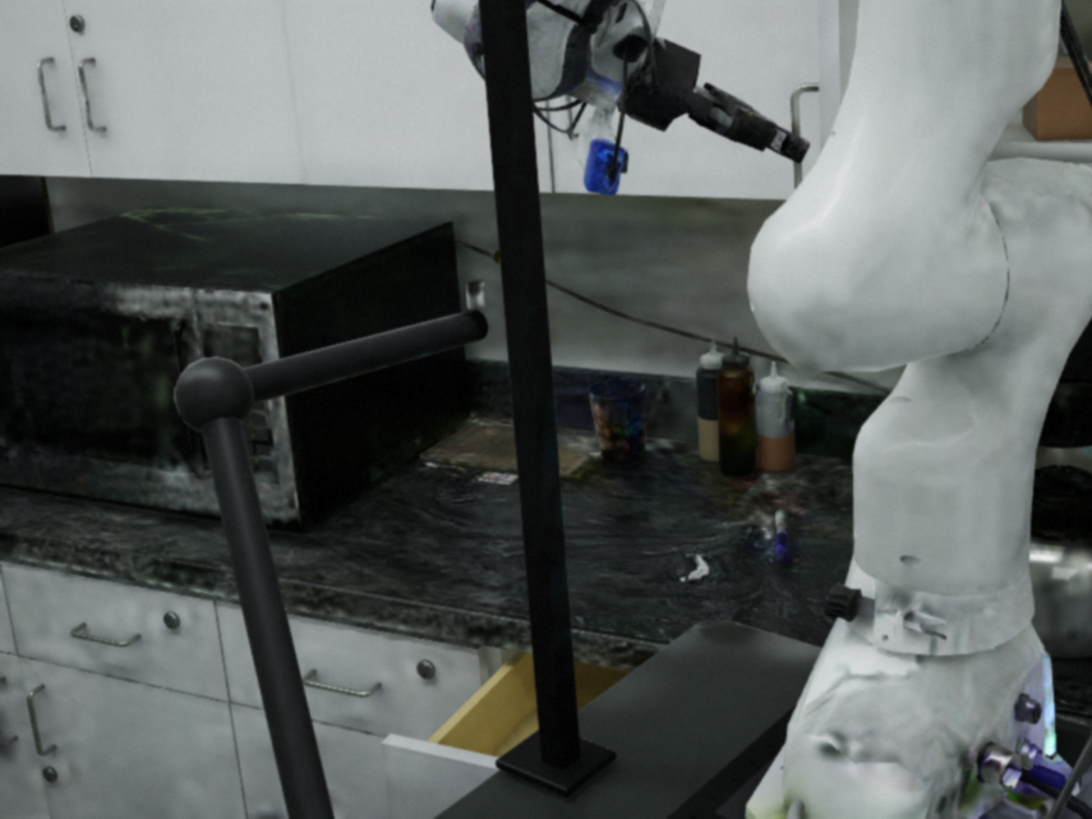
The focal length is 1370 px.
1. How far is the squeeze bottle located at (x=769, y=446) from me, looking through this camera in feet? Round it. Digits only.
7
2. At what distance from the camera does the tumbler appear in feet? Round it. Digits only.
7
